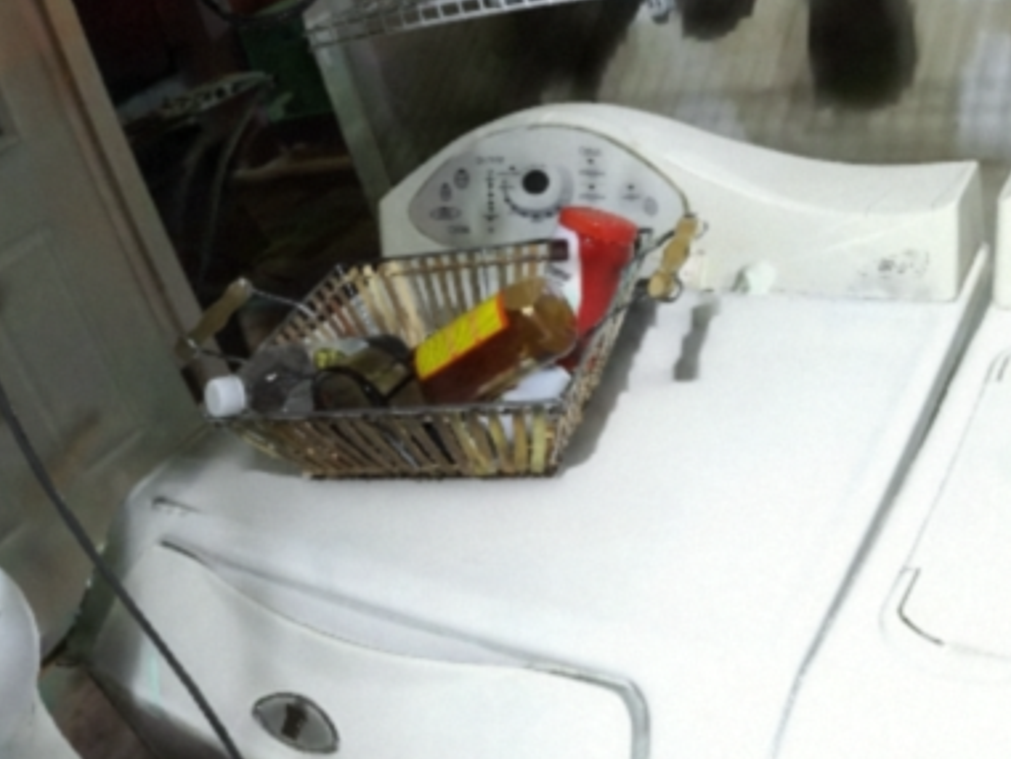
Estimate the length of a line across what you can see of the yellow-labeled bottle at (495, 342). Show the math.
True size ≈ 13.3 cm
Endpoints: (422, 385), (567, 302)
Size in the image = sqrt((567 - 422)^2 + (385 - 302)^2) = 167 px
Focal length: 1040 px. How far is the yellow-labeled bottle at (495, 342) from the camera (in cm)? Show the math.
Distance = focal length * true size / size in the image = 1040 * 13.3 / 167 = 82.8 cm
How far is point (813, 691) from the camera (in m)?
0.55
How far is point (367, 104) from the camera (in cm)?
149.8
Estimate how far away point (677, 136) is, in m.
1.00
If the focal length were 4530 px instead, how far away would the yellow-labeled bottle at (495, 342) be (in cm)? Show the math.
Distance = focal length * true size / size in the image = 4530 * 13.3 / 167 = 360.8 cm
